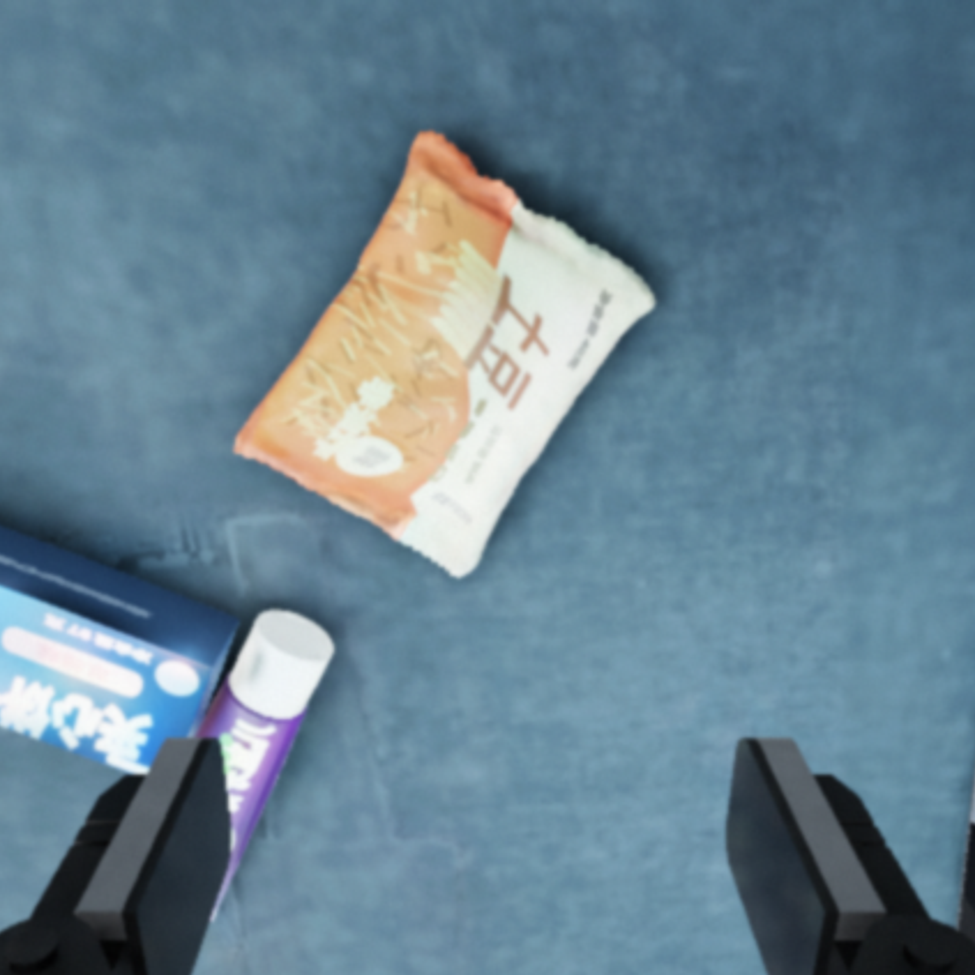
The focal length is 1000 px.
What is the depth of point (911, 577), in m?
0.41
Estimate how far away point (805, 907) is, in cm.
11.3
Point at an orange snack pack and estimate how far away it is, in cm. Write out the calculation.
Location: (388, 402)
Edges: (358, 516), (539, 214)
Size in pixels = sqrt((539 - 358)^2 + (516 - 214)^2) = 352 px
True size ≈ 12.4 cm
Distance = focal length * true size / size in pixels = 1000 * 12.4 / 352 = 35.2 cm
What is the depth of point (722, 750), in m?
0.44
